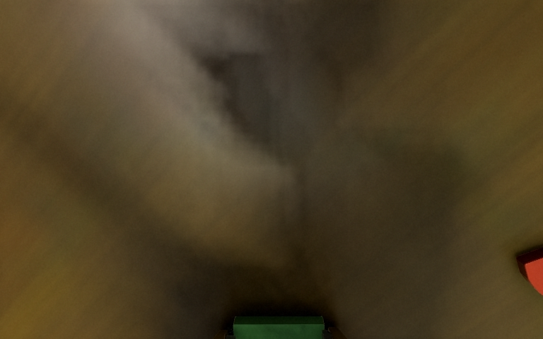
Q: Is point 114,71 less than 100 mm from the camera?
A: yep
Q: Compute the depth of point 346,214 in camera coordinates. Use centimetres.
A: The depth is 7.8 cm.
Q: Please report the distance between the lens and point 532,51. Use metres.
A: Estimated at 0.065 m.
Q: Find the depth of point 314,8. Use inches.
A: It's 2.5 in away.
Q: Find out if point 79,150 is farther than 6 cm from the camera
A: yep
